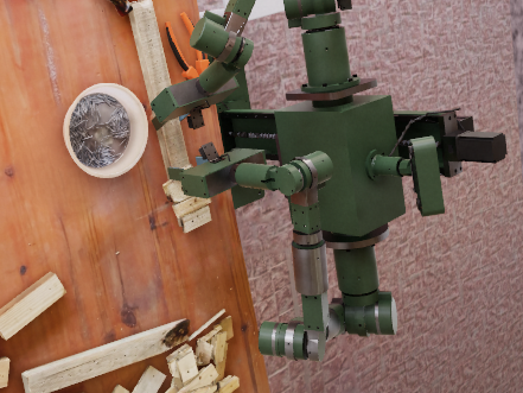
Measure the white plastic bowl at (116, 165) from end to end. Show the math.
Actual size: about 17.5 cm
Edges: (74, 161), (138, 98)
Size in pixels = sqrt((138 - 74)^2 + (161 - 98)^2) = 90 px
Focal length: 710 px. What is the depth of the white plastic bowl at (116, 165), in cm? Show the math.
Distance from the camera = focal length * actual size / size in pixels = 710 * 17.5 / 90 = 138.1 cm
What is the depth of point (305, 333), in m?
1.30
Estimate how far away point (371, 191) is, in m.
1.51
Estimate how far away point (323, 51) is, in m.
1.50
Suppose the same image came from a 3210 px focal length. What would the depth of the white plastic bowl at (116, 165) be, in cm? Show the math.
Distance from the camera = focal length * actual size / size in pixels = 3210 * 17.5 / 90 = 624.2 cm
